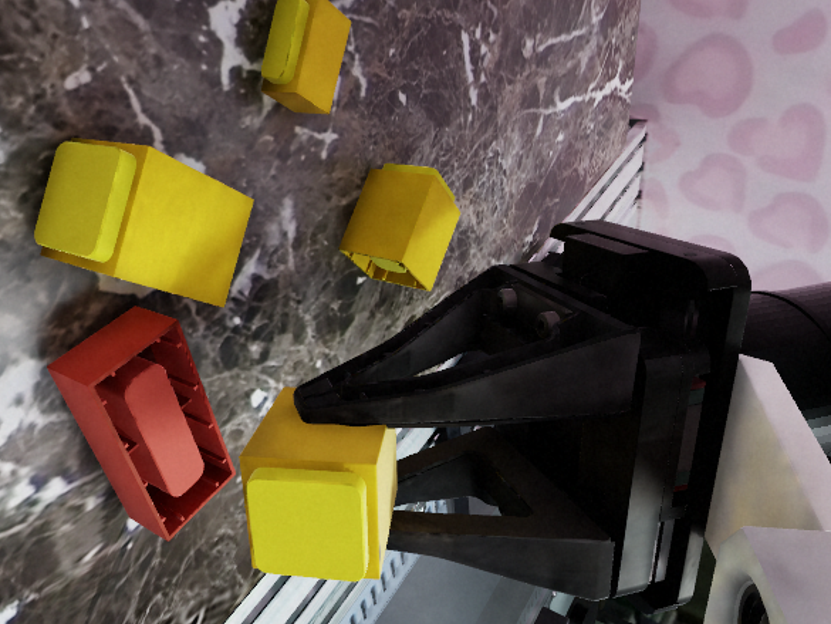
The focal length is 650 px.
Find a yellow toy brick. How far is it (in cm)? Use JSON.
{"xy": [293, 501], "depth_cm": 14.5}
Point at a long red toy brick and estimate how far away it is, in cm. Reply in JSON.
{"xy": [117, 405], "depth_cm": 18.5}
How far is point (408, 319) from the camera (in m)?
0.341
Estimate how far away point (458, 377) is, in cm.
16.1
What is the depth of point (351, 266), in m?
0.287
